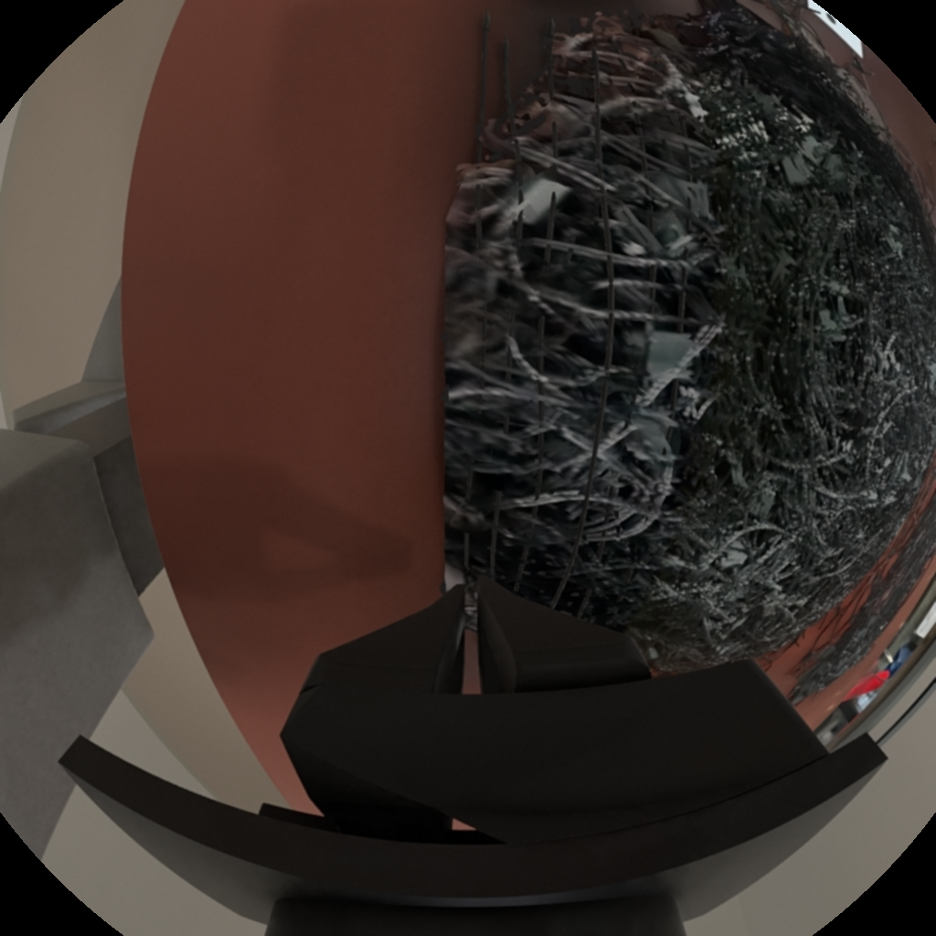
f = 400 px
Looking down the gripper's axis, the fingertips are behind point (143, 620) by 6 cm.
Looking down the gripper's axis, the fingertips are behind point (520, 569) by 1 cm.
Looking down the gripper's axis, the fingertips are behind point (101, 595) by 3 cm.
Aiming the tool tip at point (143, 620) without moving forward requires 24 cm to the left and 9 cm down.
Compared with the jaws, point (101, 595) is off to the left.
Compared with the jaws, point (520, 569) is off to the right.
